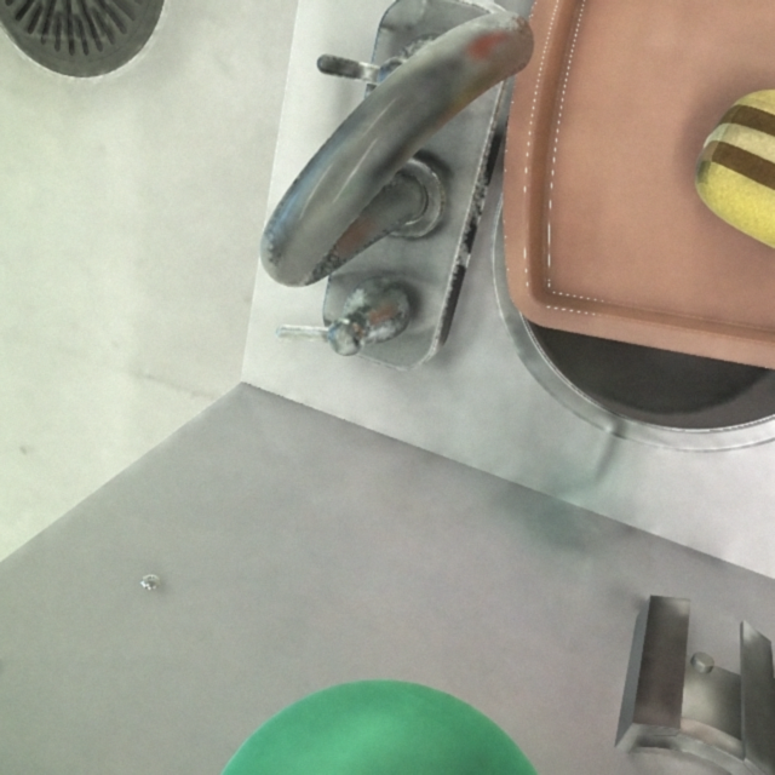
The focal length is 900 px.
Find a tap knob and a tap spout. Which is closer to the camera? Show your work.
Tap knob: pixel (386, 314), depth ≈ 37.4 cm
Tap spout: pixel (350, 165), depth ≈ 22.3 cm
Compare the depths: 22.3 < 37.4
Closer to the camera: tap spout
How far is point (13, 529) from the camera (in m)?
1.227
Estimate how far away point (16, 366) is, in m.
1.114
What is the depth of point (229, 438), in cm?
41.2
